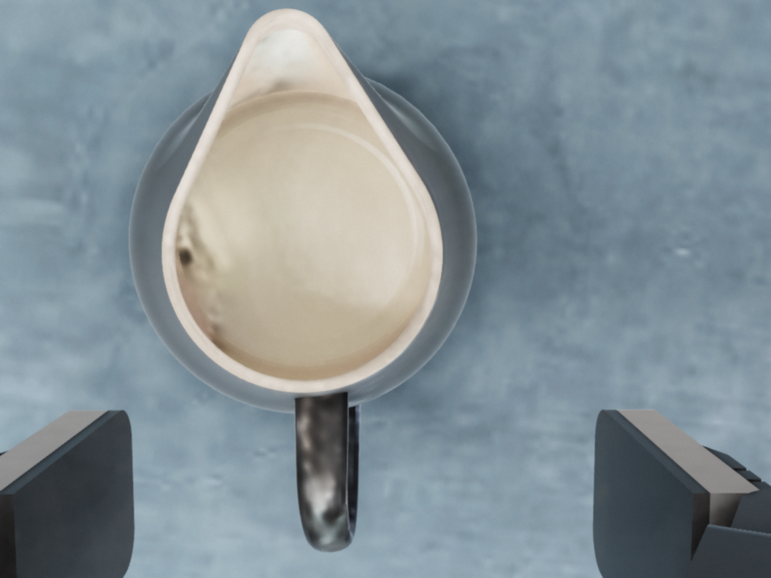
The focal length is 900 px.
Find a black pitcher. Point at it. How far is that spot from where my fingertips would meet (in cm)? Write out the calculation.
Where the fingertips would meet: pixel (363, 485), depth: about 12.0 cm
Black pitcher: pixel (264, 221), depth: about 25.9 cm
Ahead = object depth - fingertip depth = 25.9 - 12.0 = 13.9 cm
Right of the fingertips: about -3.2 cm
Down from the fingertips: about -4.6 cm
Distance = sqrt(ahead^2 + right^2 + down^2) = sqrt(13.9^2 + (-3.2)^2 + (-4.6)^2) = 15.0 cm
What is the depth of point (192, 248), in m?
0.258
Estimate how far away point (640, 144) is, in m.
0.269
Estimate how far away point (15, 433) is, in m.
0.265
